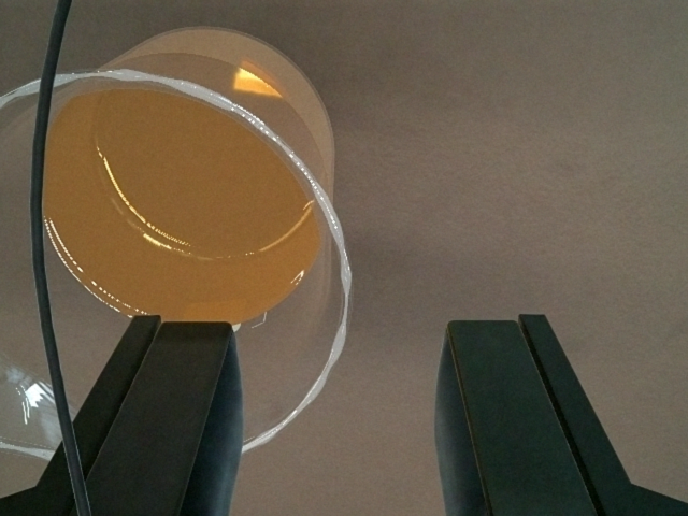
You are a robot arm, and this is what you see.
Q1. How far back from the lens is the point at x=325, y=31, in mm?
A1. Approximately 222 millimeters

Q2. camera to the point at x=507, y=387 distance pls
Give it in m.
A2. Approximately 0.104 meters

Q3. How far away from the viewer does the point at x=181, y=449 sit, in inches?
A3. Approximately 3.6 inches

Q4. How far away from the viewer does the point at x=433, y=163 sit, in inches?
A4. Approximately 9.3 inches

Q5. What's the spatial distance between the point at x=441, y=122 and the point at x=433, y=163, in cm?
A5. Approximately 1.2 centimeters

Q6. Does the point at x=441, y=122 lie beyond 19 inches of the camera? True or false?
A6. False

